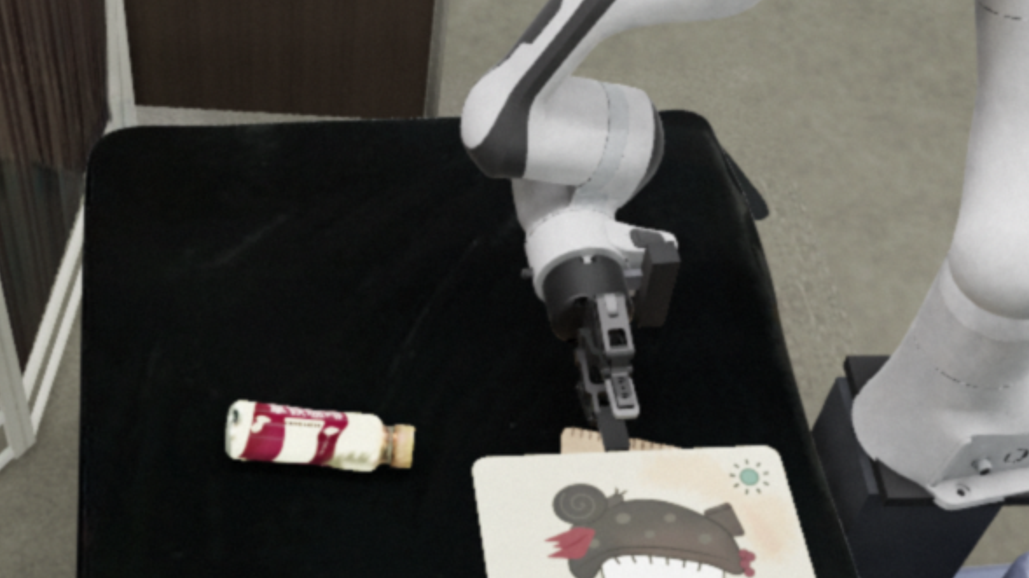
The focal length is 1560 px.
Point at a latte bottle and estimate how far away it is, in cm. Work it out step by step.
Pixel: (254, 439)
Endpoints: (225, 428), (392, 445)
Apparent span = √((392 - 225)² + (445 - 428)²) = 168 px
Real span ≈ 15.7 cm
Distance from the camera = focal length · real span / apparent span = 1560 · 15.7 / 168 = 145.8 cm
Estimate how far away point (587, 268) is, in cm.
138.2
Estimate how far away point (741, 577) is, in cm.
123.2
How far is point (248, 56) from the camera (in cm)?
249.2
